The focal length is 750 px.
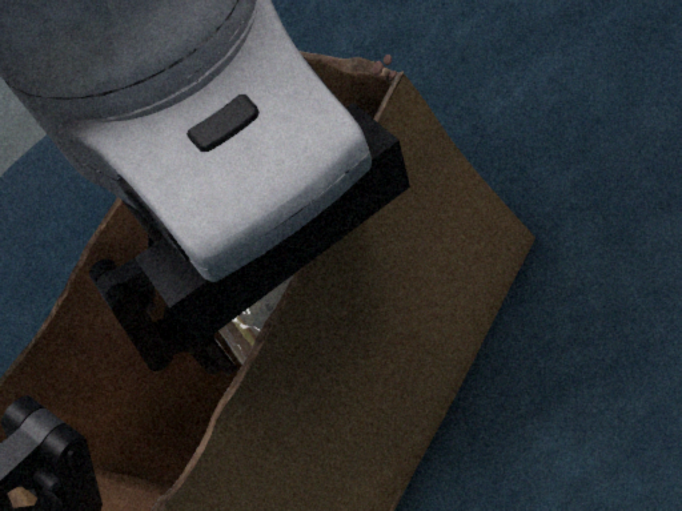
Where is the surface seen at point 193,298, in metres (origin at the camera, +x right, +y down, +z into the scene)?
(-0.045, 0.013, 0.231)

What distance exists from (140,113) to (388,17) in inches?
15.17

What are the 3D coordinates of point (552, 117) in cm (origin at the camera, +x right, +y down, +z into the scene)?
(12.5, -8.1, 44.3)

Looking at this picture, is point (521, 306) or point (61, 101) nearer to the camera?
point (61, 101)

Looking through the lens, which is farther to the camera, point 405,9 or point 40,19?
point 405,9

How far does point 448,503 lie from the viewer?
0.38 meters

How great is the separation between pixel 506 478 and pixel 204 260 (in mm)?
226

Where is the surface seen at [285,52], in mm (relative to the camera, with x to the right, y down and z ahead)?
(-17, -62, 229)

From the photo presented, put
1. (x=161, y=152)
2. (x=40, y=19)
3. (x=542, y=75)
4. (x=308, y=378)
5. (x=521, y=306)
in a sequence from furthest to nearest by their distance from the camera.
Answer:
(x=542, y=75) → (x=521, y=306) → (x=308, y=378) → (x=161, y=152) → (x=40, y=19)

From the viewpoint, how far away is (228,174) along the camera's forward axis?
0.21m

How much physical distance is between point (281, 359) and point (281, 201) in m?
0.10

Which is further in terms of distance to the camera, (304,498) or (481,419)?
(481,419)

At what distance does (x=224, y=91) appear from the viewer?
8.83 inches

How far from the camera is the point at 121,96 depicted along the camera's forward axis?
8.54 inches

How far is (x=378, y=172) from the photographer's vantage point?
248 mm

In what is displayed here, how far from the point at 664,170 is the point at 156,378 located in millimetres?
294

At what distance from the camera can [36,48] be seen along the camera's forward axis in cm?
20.6

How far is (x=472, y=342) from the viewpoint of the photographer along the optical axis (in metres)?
0.40

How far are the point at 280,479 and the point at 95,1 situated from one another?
0.21 m

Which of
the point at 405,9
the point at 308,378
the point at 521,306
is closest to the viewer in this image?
the point at 308,378

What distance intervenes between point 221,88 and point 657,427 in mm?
248

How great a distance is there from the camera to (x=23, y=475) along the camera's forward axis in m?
0.23

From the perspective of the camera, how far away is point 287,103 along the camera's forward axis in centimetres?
22.3
